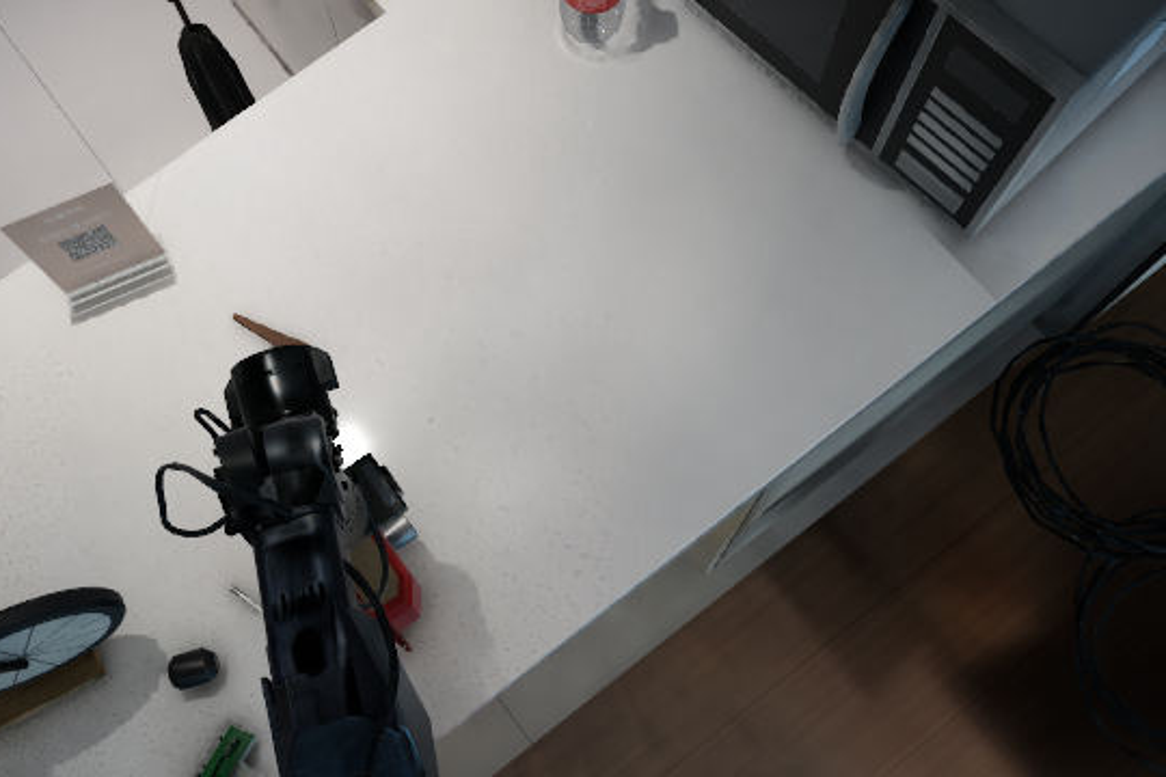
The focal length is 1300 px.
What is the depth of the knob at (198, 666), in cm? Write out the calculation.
True size ≈ 4.4 cm
Edge pixels: (168, 676), (219, 661)
Size in the image = √((219 - 168)² + (676 - 661)²) = 53 px
Depth = focal length × true size / size in the image = 1300 × 4.4 / 53 = 107.9 cm
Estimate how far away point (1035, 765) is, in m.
1.856
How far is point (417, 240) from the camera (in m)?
1.236
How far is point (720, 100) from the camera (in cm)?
125.7
